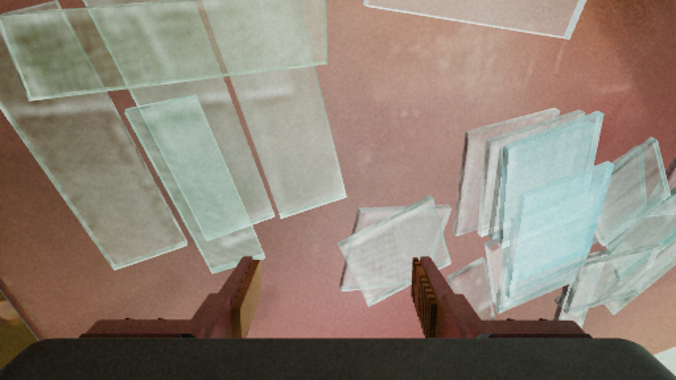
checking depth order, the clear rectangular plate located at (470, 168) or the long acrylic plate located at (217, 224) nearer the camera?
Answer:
the long acrylic plate
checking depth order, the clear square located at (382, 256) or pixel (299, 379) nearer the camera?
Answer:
pixel (299, 379)
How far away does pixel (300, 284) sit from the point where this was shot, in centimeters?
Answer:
approximately 23.3 cm
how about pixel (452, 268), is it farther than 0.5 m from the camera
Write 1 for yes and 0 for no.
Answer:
0
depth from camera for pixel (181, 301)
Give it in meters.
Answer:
approximately 0.216 m
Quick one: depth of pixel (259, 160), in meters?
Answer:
approximately 0.189 m
